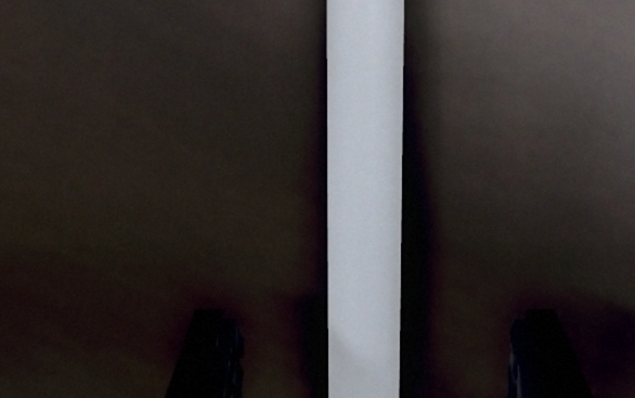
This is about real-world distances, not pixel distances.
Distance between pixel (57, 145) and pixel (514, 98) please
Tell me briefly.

Around 2.7 in, point to point.

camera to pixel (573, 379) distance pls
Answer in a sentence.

It's 6.2 in away.

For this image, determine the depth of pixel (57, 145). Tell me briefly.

Maybe 7.5 in.

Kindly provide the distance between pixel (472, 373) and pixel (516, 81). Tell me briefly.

Around 2.0 in.

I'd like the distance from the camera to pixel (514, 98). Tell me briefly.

7.3 in or so.

